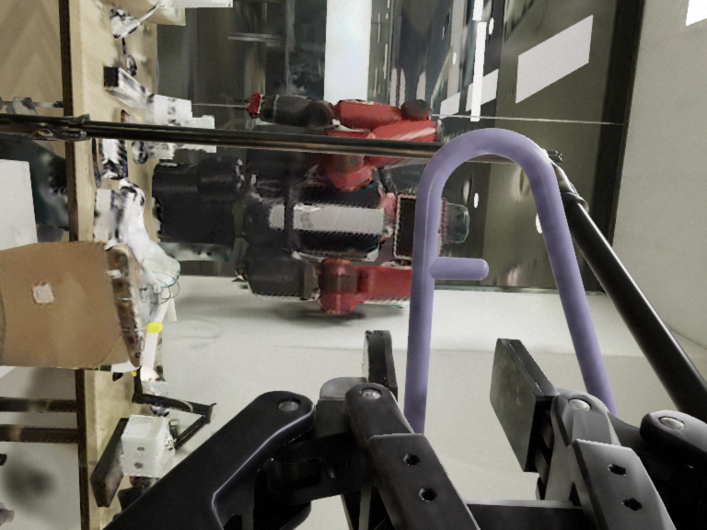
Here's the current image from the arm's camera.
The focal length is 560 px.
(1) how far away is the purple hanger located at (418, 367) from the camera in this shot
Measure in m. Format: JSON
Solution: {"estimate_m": 0.163}
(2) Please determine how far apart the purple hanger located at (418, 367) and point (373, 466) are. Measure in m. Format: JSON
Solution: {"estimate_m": 0.064}
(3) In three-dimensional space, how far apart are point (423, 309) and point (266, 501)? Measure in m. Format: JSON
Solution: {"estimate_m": 0.065}
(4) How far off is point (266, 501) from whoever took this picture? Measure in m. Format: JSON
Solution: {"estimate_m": 0.124}
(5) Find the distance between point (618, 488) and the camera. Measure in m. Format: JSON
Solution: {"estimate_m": 0.093}
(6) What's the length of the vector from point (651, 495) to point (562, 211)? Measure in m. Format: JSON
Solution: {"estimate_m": 0.079}
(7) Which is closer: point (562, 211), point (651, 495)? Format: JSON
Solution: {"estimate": "point (651, 495)"}
